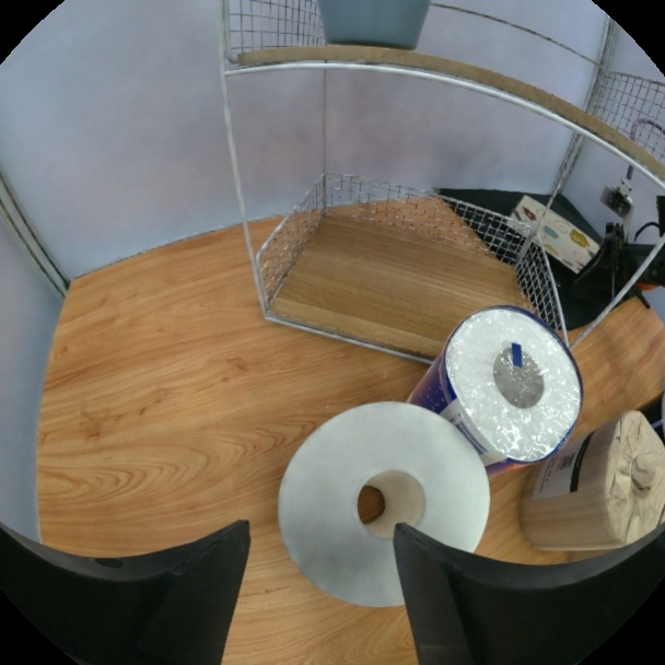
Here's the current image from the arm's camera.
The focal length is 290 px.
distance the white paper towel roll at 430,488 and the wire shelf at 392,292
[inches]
~9.0 in
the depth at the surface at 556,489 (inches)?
~6.2 in
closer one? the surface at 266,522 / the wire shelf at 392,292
the surface at 266,522
